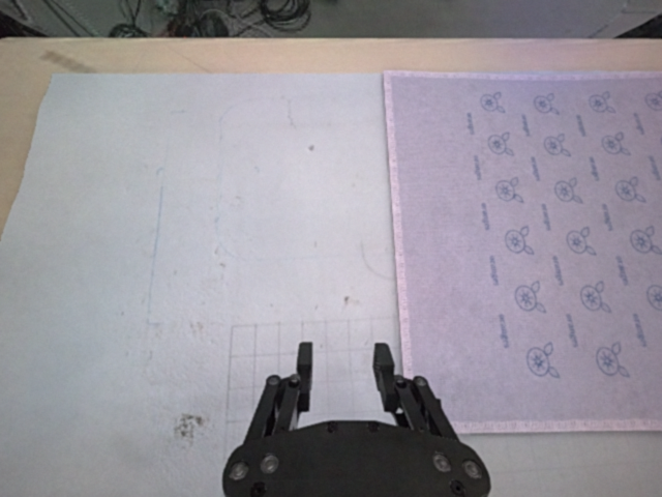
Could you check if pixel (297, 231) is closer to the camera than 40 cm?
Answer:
Yes
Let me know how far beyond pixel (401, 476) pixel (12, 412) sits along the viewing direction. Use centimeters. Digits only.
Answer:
11.7
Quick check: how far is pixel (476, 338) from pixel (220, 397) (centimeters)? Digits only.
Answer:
21.3
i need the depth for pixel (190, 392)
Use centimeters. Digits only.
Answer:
21.8
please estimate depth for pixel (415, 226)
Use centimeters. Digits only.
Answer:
25.9
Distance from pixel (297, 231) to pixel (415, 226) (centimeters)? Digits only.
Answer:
11.0
